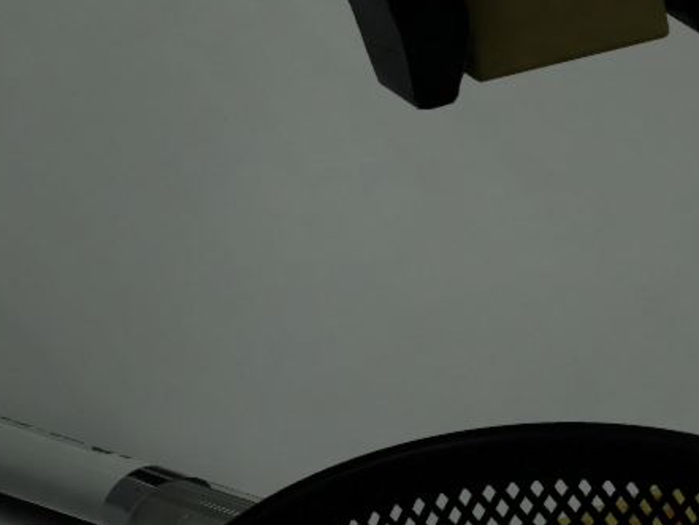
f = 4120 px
Seen from the camera, the grey grip pen at column 156, row 517 lies at a depth of 60.1 cm.
Between the spot at pixel column 436, row 389 and the spot at pixel column 626, row 29, the one that comes first in depth is the spot at pixel column 626, row 29.
The distance between the lens and the spot at pixel column 76, row 229 is 68.9 cm.
The camera sees the spot at pixel column 42, row 203 at a depth of 69.7 cm.
distance from the grey grip pen at column 156, row 517 to the spot at pixel column 42, row 203 is roughly 11.0 cm
The camera sees the spot at pixel column 450, row 318 at a depth of 65.5 cm.
The spot at pixel column 200, row 422 sits 63.6 cm from the camera.
